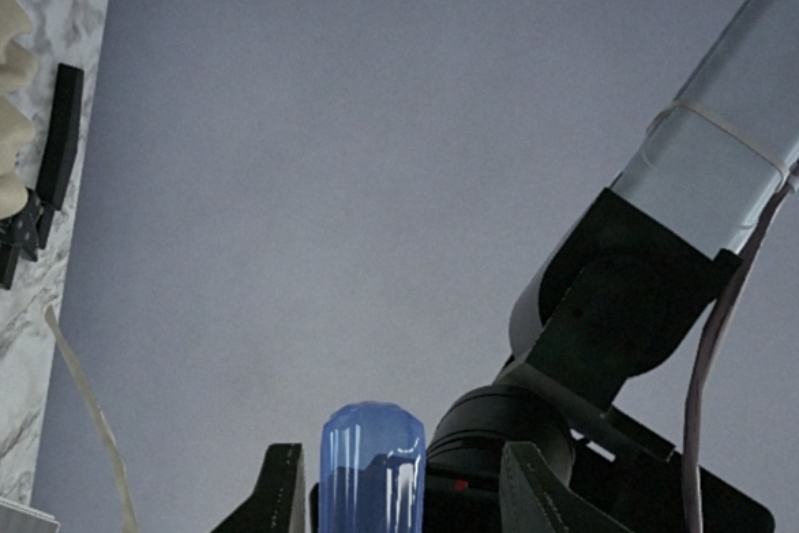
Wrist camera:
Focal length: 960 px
* **left or right from the fingertips to point (678, 509):** Right
* **camera depth of point (766, 18):** 38 cm
* **in-plane offset from the gripper axis to point (766, 18):** Right: 16 cm, then up: 11 cm
